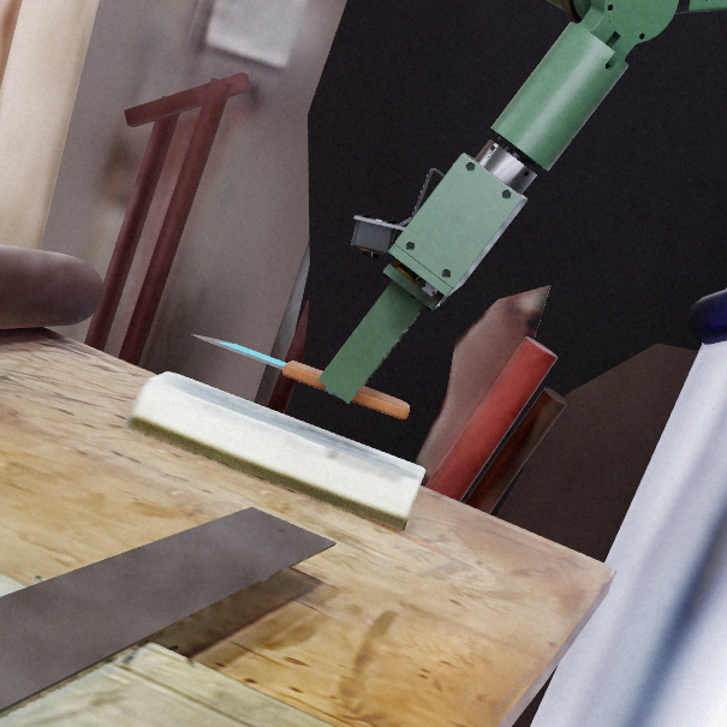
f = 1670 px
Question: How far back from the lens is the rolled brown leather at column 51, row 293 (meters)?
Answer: 1.152 meters.

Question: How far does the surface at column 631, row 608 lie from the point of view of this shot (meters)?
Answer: Somewhere near 1.815 meters.

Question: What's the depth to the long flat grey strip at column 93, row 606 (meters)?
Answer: I'd estimate 0.614 meters.

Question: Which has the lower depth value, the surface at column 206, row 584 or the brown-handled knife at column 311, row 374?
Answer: The surface at column 206, row 584 is nearer.

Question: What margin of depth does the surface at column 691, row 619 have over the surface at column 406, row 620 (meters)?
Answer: by 0.944 meters

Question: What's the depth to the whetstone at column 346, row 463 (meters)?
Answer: 1.009 meters or so.

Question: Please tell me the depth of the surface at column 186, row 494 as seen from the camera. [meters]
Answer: I'd estimate 0.919 meters.

